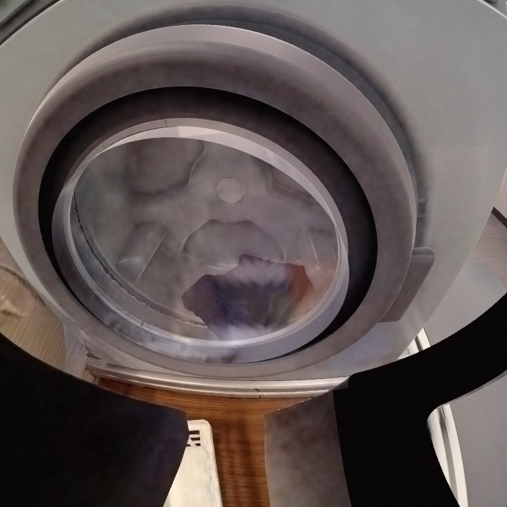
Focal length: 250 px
Query: What's the forward offset of the washing machine door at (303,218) from the fingertips along the tool axis in mm? Just the number.
Result: 53
Query: Hand frame: the washing machine door's up/down offset from the tool axis in mm?
Result: up by 68
Query: For the washing machine door, what's the left/right correction for the gripper in mm?
Result: right by 32
Query: What planar move lines the claw up with the surface at (148,95), no forward motion in mm?
Result: left by 31, then up by 114
Query: How much does the wrist need to advance for the fingertips to be even with the surface at (453,271) in mm? Just the number.
Result: 74
Query: Along the direction of approach, how far does the surface at (383,140) lie ahead of the tips in mm? Just the number.
Result: 9
